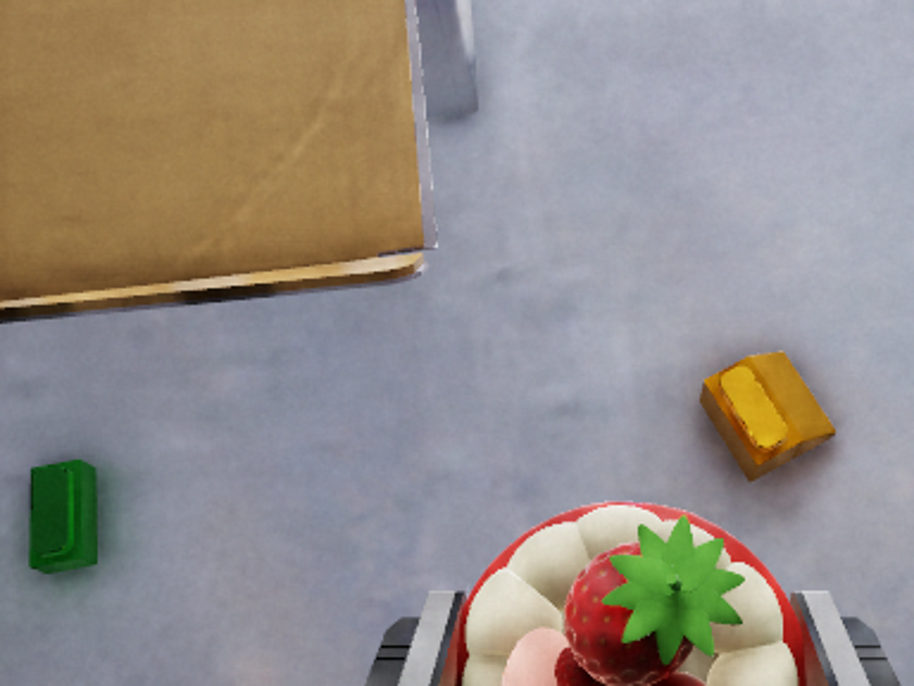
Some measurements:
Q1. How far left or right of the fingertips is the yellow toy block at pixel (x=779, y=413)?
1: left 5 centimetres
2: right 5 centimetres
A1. 2: right 5 centimetres

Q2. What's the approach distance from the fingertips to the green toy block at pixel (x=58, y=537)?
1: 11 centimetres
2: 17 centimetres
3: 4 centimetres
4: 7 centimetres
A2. 1: 11 centimetres

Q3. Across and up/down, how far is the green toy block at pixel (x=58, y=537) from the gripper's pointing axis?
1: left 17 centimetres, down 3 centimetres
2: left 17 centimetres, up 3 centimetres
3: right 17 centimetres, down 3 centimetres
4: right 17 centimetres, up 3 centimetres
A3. 1: left 17 centimetres, down 3 centimetres

